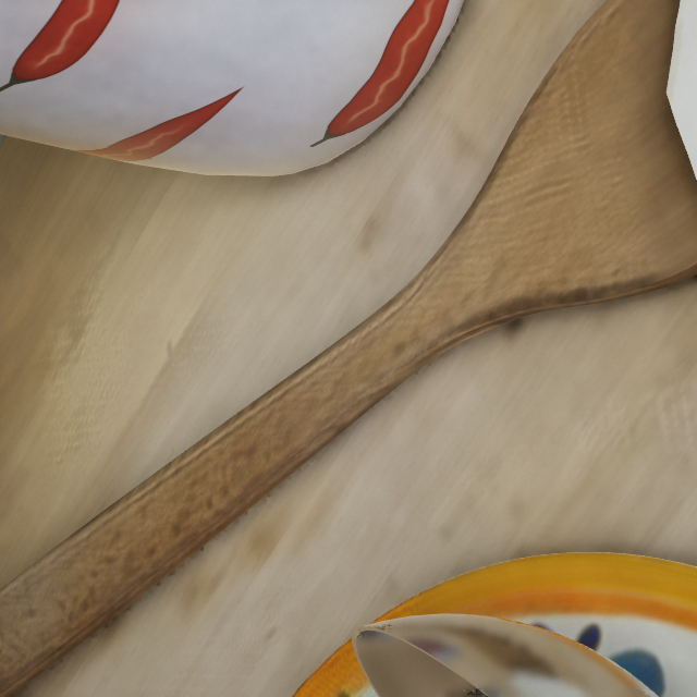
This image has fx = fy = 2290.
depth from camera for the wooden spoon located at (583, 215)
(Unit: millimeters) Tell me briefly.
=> 489 mm or so.
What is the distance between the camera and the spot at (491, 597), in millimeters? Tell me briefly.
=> Roughly 483 mm.
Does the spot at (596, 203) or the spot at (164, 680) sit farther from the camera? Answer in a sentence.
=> The spot at (164, 680) sits farther back.
